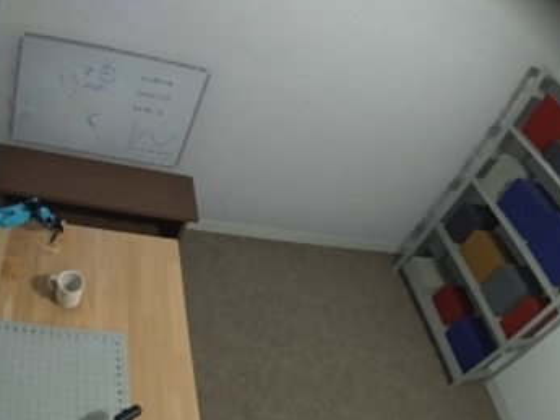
- Let me know the depth of the spot at pixel (51, 85). Measure in centimeters.
- 179 cm
- Checking: how far is the spot at pixel (143, 166) from my camera right now? Measure in centimeters.
- 228 cm
- Does the cutting mat at (10, 414) appear closer to the camera than the white mug at (68, 278) in this picture? Return a boolean.
- true
- What is the distance between the camera and the spot at pixel (215, 255)? Measure in centimeters.
- 263 cm
- what is distance between the white mug at (68, 278) and the spot at pixel (215, 255)
Measure in centimeters.
- 147 cm
- Does the spot at pixel (330, 402) or the spot at pixel (91, 339) sit farther from the camera?
- the spot at pixel (330, 402)
- the camera and the spot at pixel (349, 101) more than 500 cm apart? Return a boolean.
- false
